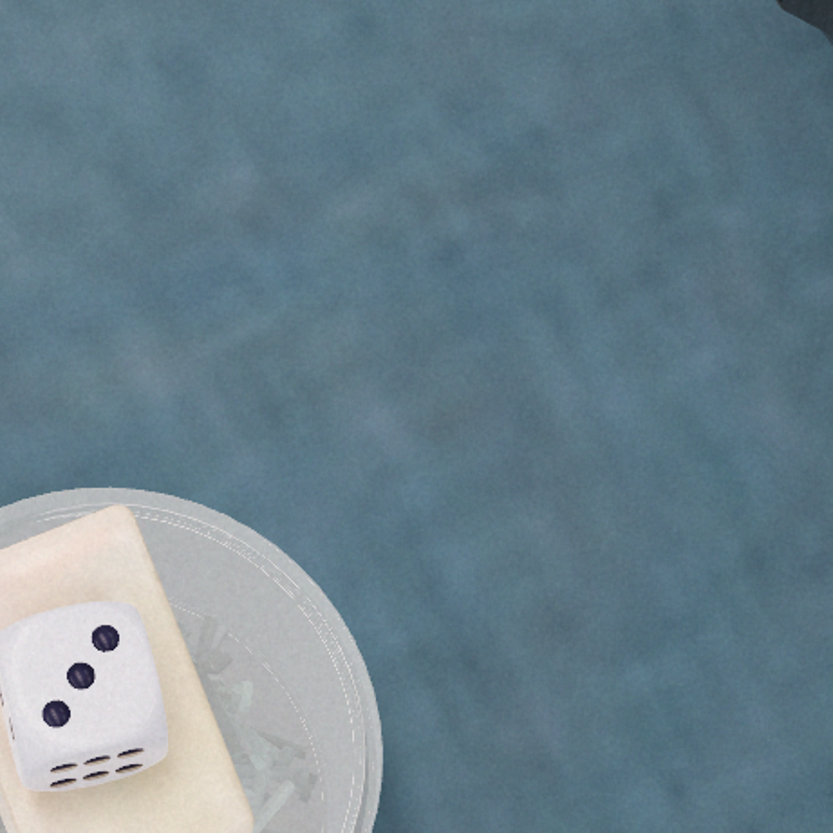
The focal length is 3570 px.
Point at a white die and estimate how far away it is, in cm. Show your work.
Position in the image: (71, 739)
Endpoints: (3, 713), (158, 677)
Apparent span = sqrt((158 - 3)^2 + (713 - 677)^2) = 159 px
Actual span ≈ 1.8 cm
Depth = focal length * actual span / apparent span = 3570 * 1.8 / 159 = 40.4 cm
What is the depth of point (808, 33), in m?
0.494
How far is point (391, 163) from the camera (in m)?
0.485
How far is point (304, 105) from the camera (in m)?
0.488
